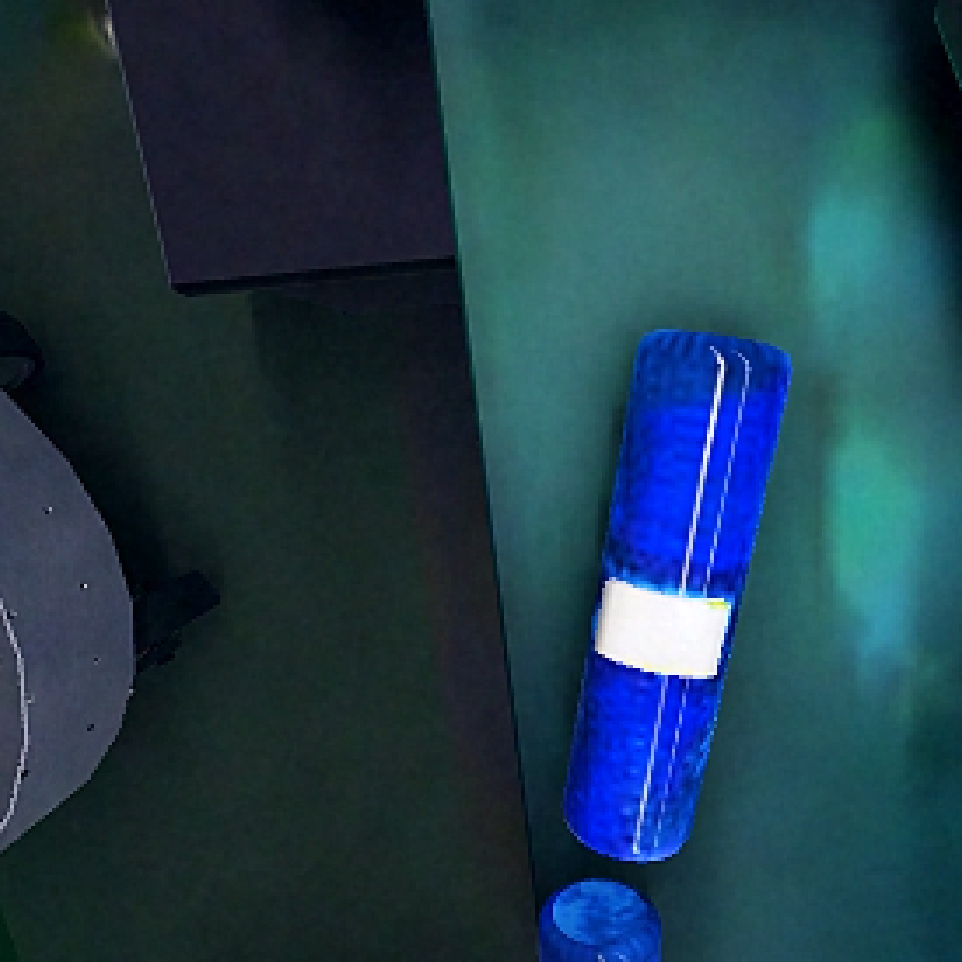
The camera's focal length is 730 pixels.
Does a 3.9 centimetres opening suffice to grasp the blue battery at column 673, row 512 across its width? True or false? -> true
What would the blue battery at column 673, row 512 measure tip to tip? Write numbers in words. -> six centimetres
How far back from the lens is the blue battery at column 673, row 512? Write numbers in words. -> eight centimetres
